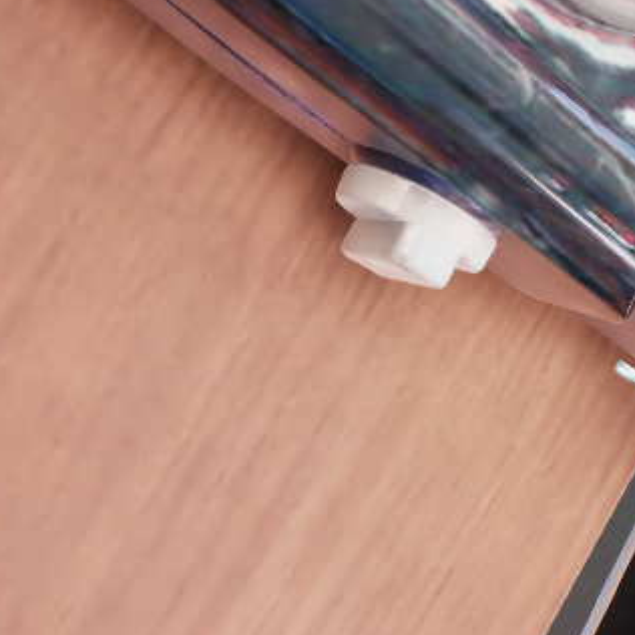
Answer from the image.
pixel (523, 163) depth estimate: 18 cm.
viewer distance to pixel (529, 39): 18 cm.
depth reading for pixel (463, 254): 19 cm.
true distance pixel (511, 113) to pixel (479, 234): 2 cm.
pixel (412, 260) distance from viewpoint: 18 cm.
